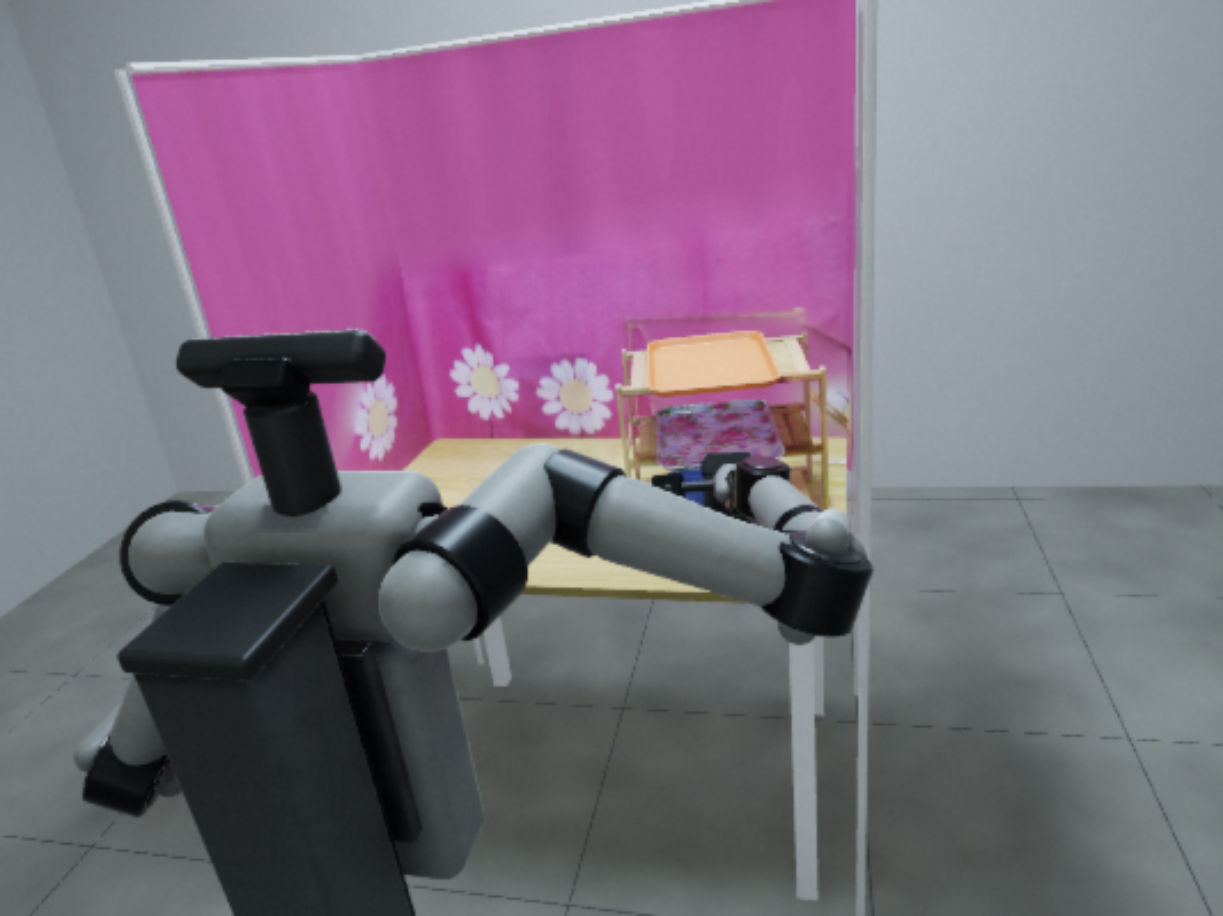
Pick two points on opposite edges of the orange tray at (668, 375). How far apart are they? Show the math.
Real span: about 22.7 cm
Opposite edges: (647, 369), (772, 357)
Apparent span = sqrt((772 - 647)^2 + (369 - 357)^2) = 126 px
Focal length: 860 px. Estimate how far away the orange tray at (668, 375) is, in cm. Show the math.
Distance from the camera = focal length * real span / apparent span = 860 * 22.7 / 126 = 154.9 cm
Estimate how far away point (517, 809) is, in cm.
202.5
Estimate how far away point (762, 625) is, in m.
2.556
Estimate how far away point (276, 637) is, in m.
0.615
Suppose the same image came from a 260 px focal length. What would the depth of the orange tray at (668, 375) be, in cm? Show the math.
Distance from the camera = focal length * real span / apparent span = 260 * 22.7 / 126 = 46.8 cm
